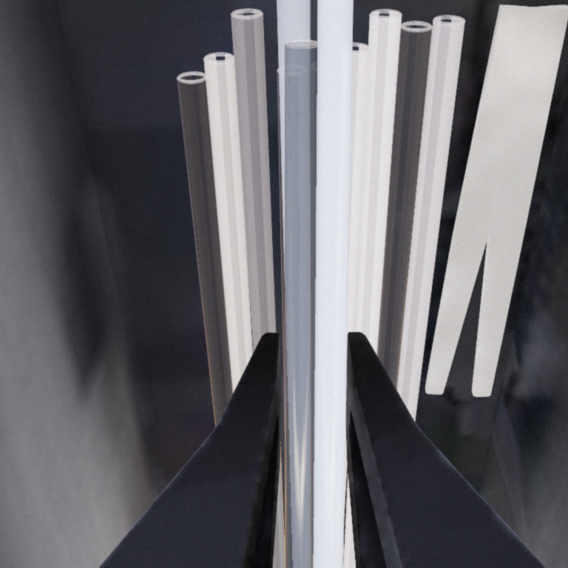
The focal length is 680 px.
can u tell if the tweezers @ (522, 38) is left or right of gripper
Confirmed: right.
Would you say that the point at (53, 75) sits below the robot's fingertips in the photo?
No.
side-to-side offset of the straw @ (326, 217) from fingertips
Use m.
0.002 m to the right, roughly.
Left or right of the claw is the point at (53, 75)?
Pretty sure it's left.
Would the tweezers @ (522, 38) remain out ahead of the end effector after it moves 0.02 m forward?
Yes.
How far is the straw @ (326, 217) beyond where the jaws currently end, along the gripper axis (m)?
Something like 0.007 m.
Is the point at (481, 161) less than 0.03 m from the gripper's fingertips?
No.
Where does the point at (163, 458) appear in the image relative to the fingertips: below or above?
In the image, the point at (163, 458) is below the fingertips.
